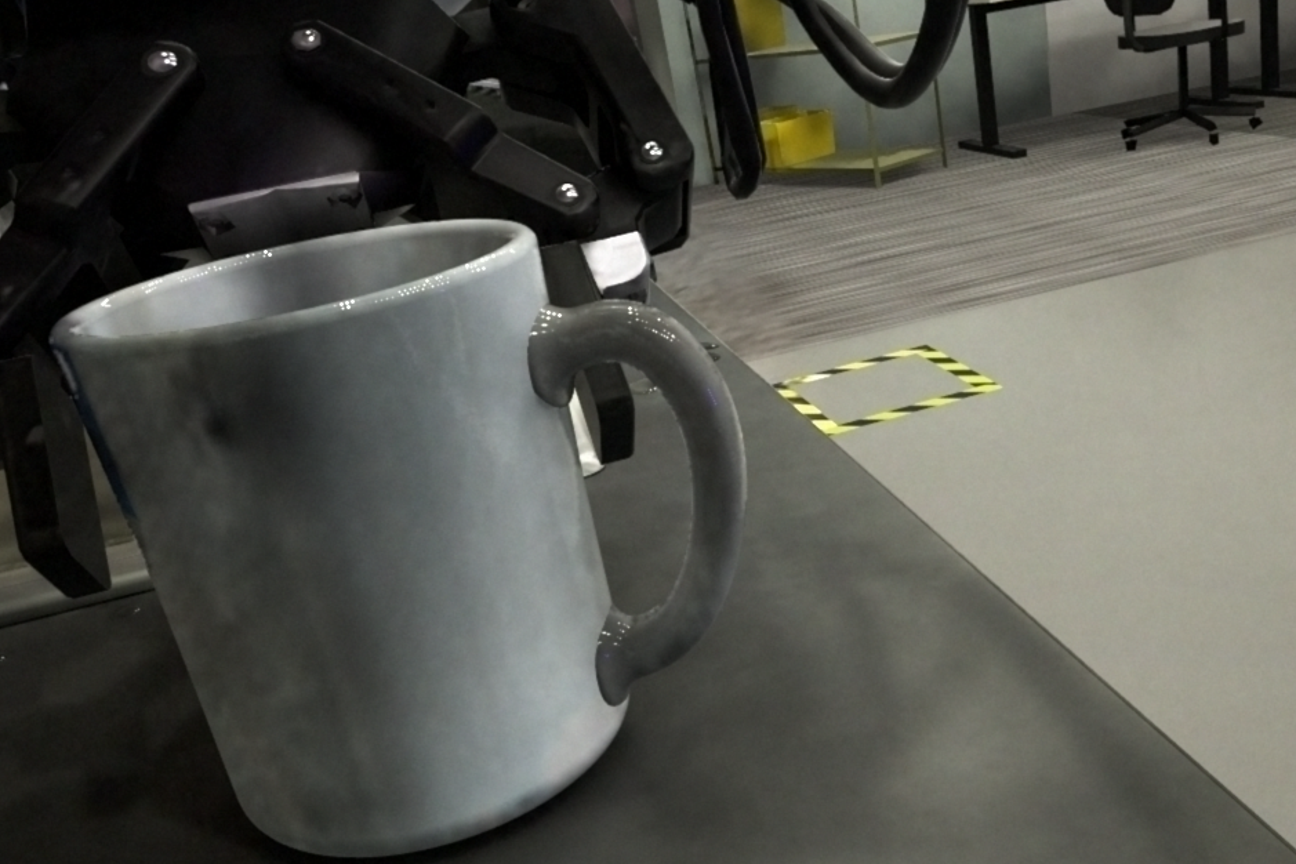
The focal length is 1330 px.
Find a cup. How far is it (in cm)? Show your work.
Location: (416, 399)
Opposite edges: (166, 616), (725, 384)
Apparent size = sqrt((725 - 166)^2 + (616 - 384)^2) = 605 px
True size: about 9.2 cm
Depth = focal length * true size / apparent size = 1330 * 9.2 / 605 = 20.2 cm
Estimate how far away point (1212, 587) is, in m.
2.090
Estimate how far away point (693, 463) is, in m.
0.218
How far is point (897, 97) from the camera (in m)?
0.236
